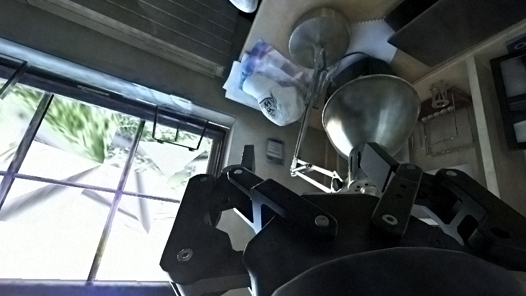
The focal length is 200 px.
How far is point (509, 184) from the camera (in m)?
0.499
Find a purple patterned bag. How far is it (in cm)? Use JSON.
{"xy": [255, 64], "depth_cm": 70.2}
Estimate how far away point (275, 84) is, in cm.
76.6
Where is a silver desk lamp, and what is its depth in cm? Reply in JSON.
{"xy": [369, 101], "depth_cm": 27.9}
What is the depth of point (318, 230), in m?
0.072
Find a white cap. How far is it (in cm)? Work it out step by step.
Location: (279, 94)
Edge pixels: (257, 73), (297, 119)
Size in pixels = √((297 - 257)² + (119 - 73)²) = 61 px
Physical size ≈ 23.1 cm
Distance = focal length · physical size / size in pixels = 200 · 23.1 / 61 = 75.7 cm
